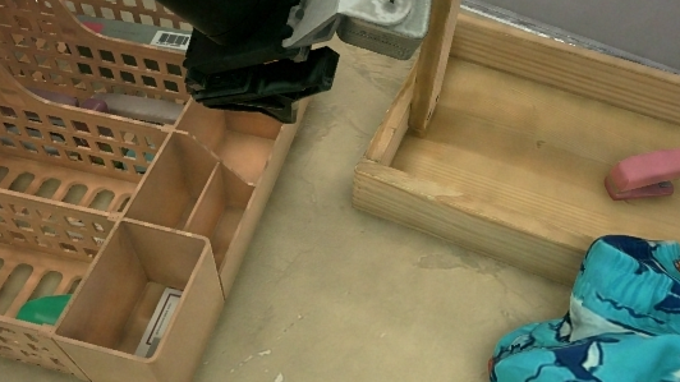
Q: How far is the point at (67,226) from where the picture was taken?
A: 40.3 centimetres.
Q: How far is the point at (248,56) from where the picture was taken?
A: 30.7 centimetres.
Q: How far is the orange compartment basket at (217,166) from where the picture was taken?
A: 43.5 centimetres.
